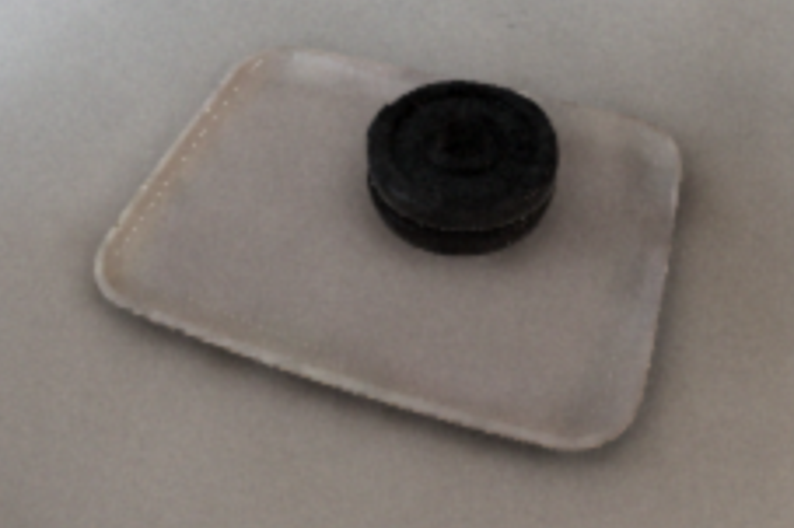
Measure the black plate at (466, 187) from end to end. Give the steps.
Actual size ≈ 9.0 cm
Edge pixels: (367, 155), (559, 155)
Size in the image = 559 - 367 = 192 px
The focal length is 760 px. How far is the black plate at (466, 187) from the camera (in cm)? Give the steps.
Depth = focal length × actual size / size in the image = 760 × 9.0 / 192 = 35.6 cm
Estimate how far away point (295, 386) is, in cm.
30.6
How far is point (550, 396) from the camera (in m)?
0.302
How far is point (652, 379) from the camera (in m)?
0.313
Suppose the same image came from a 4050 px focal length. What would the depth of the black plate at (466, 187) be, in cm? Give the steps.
Depth = focal length × actual size / size in the image = 4050 × 9.0 / 192 = 189.8 cm
